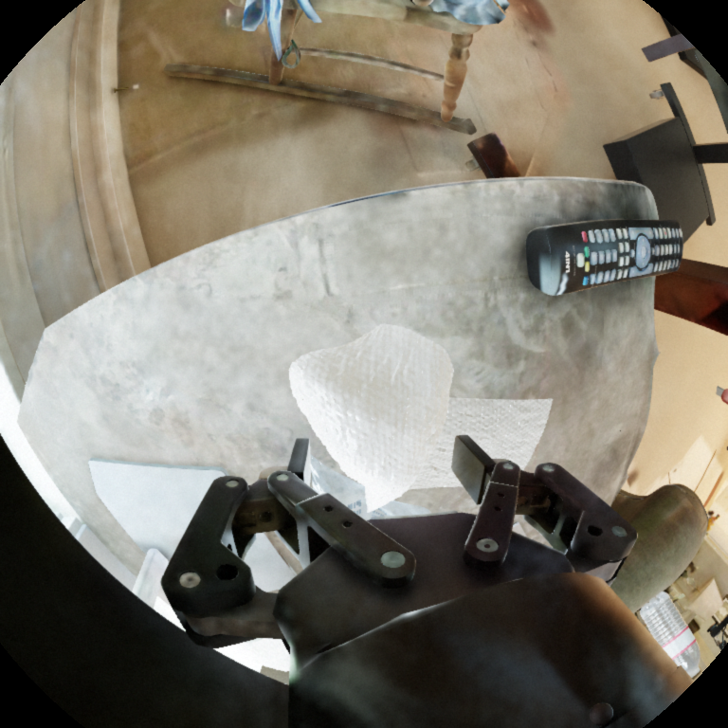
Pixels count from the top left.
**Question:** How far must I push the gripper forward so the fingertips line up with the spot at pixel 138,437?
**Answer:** The spot at pixel 138,437: 4.0 cm.

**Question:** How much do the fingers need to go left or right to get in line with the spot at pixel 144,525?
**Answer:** Something like 21.6 cm to the left.

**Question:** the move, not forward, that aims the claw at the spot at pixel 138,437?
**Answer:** 17.9 cm to the left and 1.6 cm down, roughly.

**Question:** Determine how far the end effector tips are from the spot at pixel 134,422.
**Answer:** About 18.3 cm from the spot at pixel 134,422.

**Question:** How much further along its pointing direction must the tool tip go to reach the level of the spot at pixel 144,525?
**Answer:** Looks like 5.3 cm.

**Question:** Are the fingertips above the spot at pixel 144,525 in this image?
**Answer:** Yes.

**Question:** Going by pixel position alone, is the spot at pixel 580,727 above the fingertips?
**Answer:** No.

